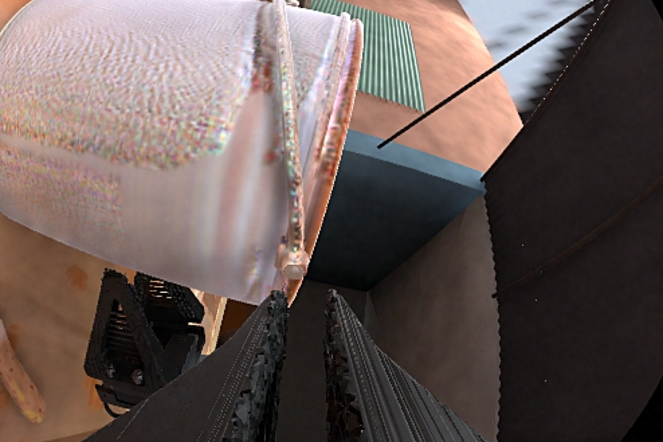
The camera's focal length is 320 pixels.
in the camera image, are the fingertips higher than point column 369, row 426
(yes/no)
yes
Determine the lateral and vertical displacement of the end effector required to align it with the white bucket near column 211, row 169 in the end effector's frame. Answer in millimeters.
33 millimeters to the left, 37 millimeters up
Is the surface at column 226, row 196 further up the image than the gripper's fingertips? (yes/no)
yes
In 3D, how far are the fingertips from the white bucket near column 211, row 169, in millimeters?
56 millimeters
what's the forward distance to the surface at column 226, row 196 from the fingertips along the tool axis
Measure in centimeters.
2 centimeters
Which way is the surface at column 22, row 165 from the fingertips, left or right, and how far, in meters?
0.13 meters to the left
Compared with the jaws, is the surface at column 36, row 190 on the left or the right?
left
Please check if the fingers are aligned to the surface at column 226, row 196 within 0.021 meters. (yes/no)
no
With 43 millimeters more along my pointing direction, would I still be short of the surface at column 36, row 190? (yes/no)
no
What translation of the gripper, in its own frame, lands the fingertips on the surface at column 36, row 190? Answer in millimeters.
125 millimeters to the left, 32 millimeters up, 24 millimeters forward
